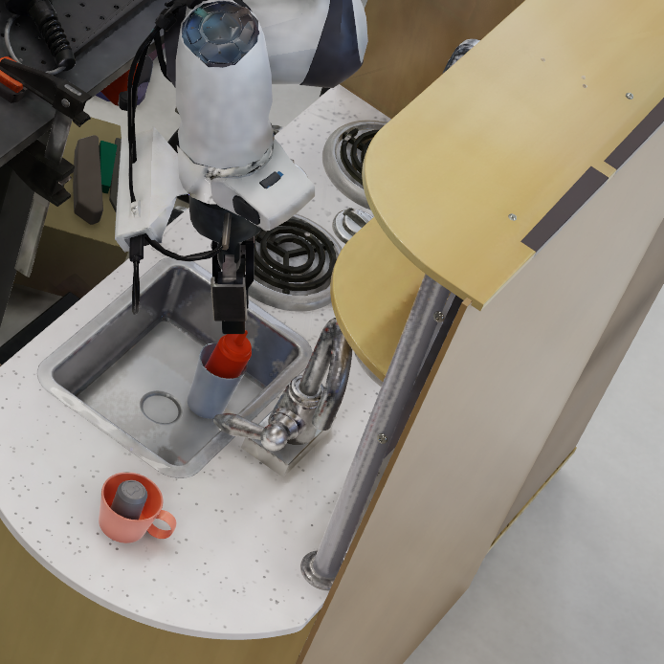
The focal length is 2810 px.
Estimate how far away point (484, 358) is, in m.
2.502
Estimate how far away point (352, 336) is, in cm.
246.7
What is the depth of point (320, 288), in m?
2.849
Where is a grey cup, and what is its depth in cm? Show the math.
Pixel: (216, 388)
Edge pixels: (195, 372), (233, 393)
Size in pixels = sqrt((233 - 195)^2 + (393 - 372)^2) = 43 px
True size: about 4.3 cm
Depth = focal length * true size / size in pixels = 2810 * 4.3 / 43 = 281.0 cm
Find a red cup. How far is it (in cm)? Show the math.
Pixel: (130, 533)
Edge pixels: (131, 472), (139, 538)
Size in pixels = sqrt((139 - 131)^2 + (538 - 472)^2) = 66 px
True size: about 6.1 cm
Depth = focal length * true size / size in pixels = 2810 * 6.1 / 66 = 259.7 cm
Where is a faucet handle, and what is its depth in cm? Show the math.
Pixel: (235, 424)
Edge pixels: (222, 431), (296, 432)
Size in pixels = sqrt((296 - 222)^2 + (432 - 431)^2) = 74 px
True size: about 7.0 cm
Depth = focal length * true size / size in pixels = 2810 * 7.0 / 74 = 265.8 cm
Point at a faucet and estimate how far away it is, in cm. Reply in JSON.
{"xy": [337, 382], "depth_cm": 252.5}
